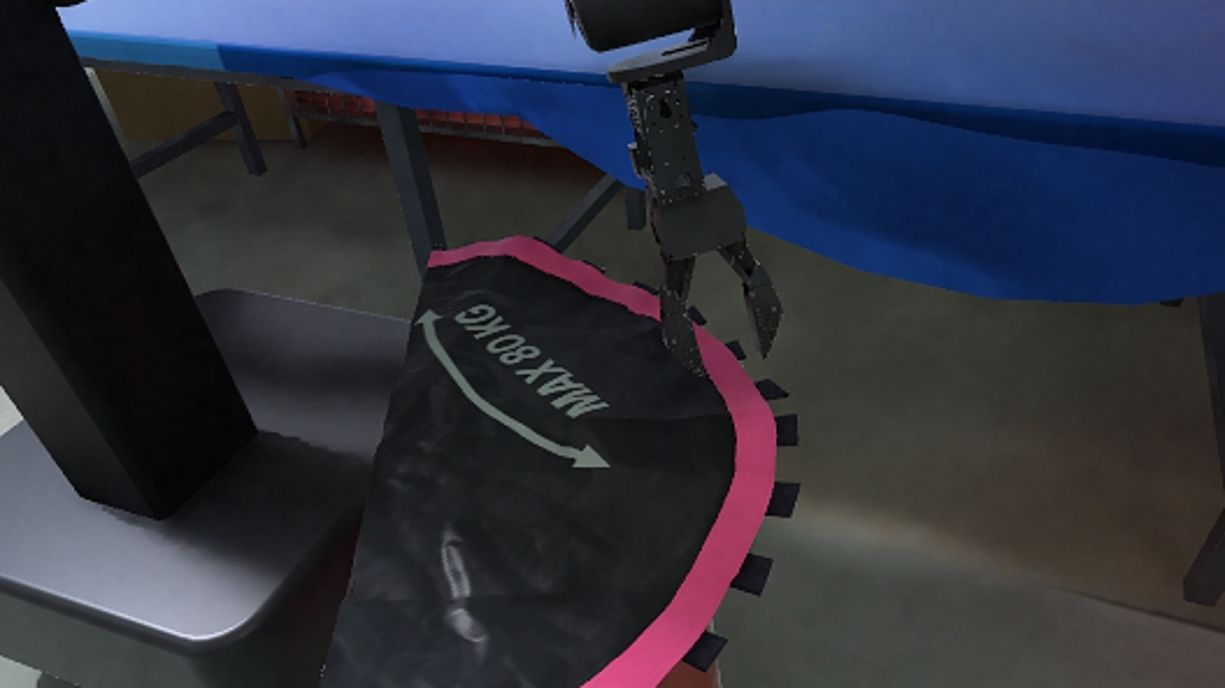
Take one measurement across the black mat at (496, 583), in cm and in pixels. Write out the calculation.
True span: about 32.5 cm
Edge pixels: (356, 545), (724, 645)
Span in the image = sqrt((724 - 356)^2 + (645 - 545)^2) = 381 px
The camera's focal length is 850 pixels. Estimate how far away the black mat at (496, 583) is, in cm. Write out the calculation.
Distance = focal length * true span / span in the image = 850 * 32.5 / 381 = 72.5 cm
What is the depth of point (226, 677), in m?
0.938
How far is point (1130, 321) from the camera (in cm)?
179.4
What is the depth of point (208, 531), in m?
1.028
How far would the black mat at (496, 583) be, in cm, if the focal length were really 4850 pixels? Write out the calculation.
Distance = focal length * true span / span in the image = 4850 * 32.5 / 381 = 413.7 cm
